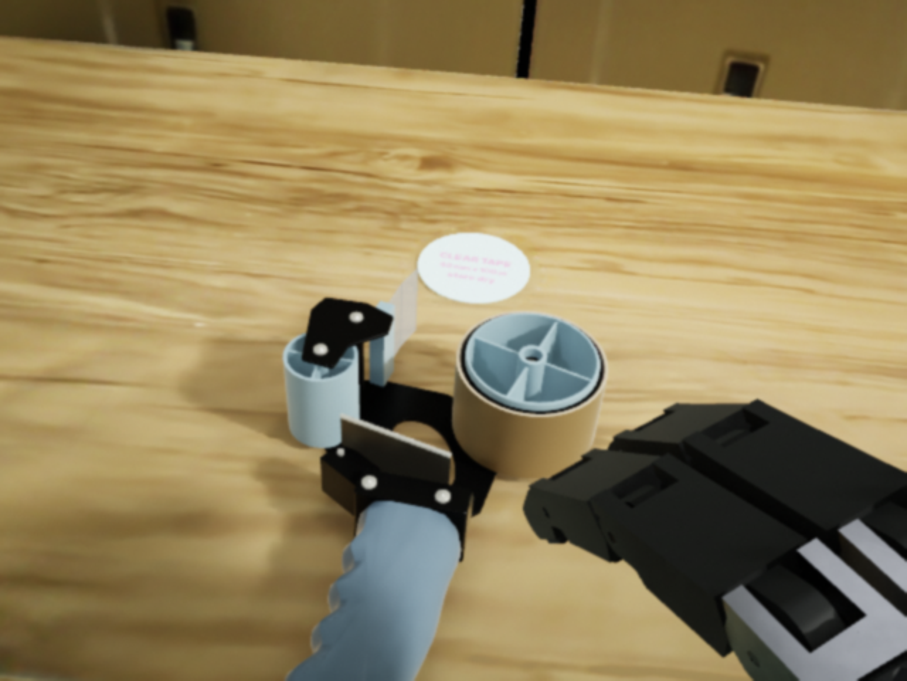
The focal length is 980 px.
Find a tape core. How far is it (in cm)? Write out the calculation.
Pixel: (498, 450)
Endpoints: (453, 389), (601, 399)
Span in pixels = √((601 − 453)² + (399 − 389)²) = 148 px
Actual span ≈ 7.7 cm
Depth = focal length × actual span / span in pixels = 980 × 7.7 / 148 = 51.0 cm
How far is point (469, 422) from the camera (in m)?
0.512
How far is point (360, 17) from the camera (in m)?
1.352
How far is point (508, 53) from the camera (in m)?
1.361
